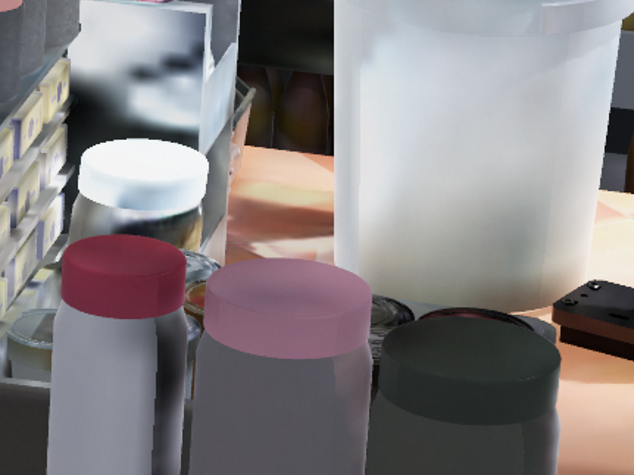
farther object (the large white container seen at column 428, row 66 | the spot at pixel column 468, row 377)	The large white container seen at column 428, row 66
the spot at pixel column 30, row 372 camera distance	2.33 meters
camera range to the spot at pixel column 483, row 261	2.64 meters
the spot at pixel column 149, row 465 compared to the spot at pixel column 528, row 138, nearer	The spot at pixel column 149, row 465
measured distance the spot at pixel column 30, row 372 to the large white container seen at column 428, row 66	0.41 meters
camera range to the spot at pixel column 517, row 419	2.11 meters
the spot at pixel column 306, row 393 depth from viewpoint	2.12 meters
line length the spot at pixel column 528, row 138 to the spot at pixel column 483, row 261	0.09 meters
